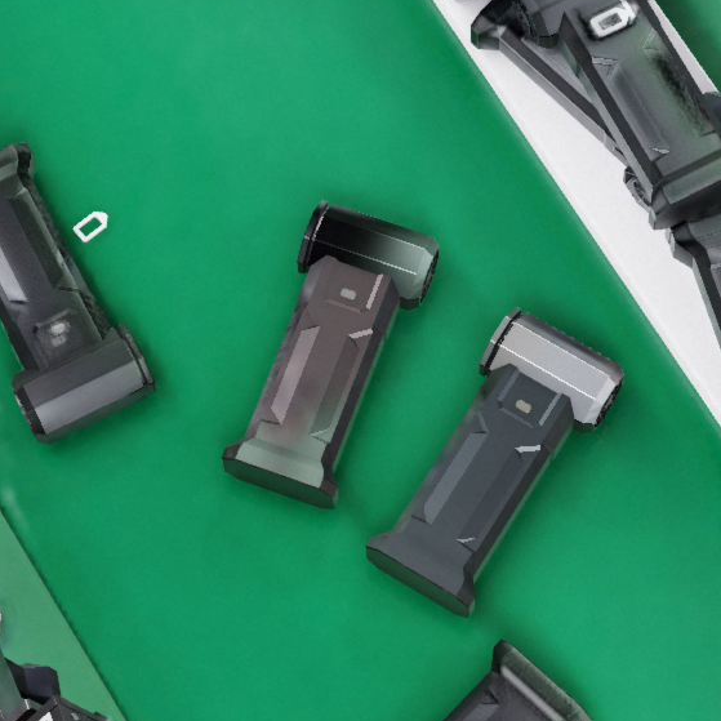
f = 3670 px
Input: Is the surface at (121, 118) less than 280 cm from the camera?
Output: Yes
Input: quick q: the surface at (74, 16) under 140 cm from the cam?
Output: No
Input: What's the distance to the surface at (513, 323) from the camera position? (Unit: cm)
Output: About 193 cm
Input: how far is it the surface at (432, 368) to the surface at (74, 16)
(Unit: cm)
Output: About 29 cm
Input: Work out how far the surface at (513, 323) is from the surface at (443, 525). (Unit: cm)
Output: About 12 cm
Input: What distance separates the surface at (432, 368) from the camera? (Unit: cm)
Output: About 196 cm
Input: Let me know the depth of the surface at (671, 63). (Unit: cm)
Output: About 193 cm
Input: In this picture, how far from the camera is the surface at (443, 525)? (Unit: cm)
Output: About 189 cm
